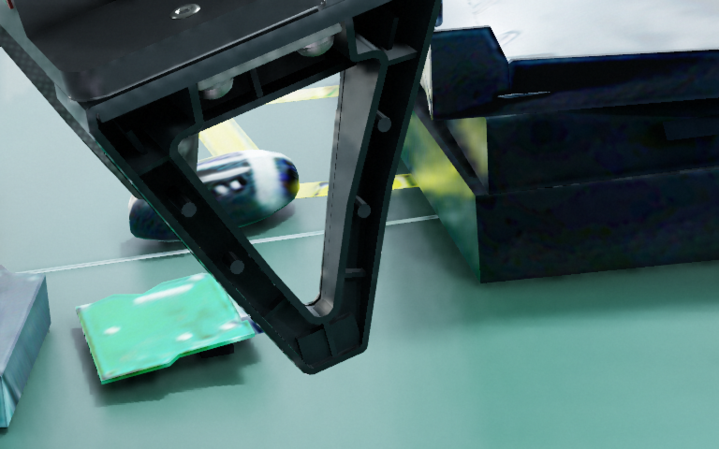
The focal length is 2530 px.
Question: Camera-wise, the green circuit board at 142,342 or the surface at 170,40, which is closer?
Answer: The surface at 170,40.

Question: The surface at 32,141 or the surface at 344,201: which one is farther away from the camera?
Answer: The surface at 32,141.

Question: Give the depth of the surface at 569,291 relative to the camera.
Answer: 97.9 centimeters.

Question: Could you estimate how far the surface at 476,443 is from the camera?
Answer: 84.6 centimeters.

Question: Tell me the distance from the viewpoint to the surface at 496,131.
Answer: 96.9 centimeters.

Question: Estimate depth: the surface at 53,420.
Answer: 89.2 centimeters.

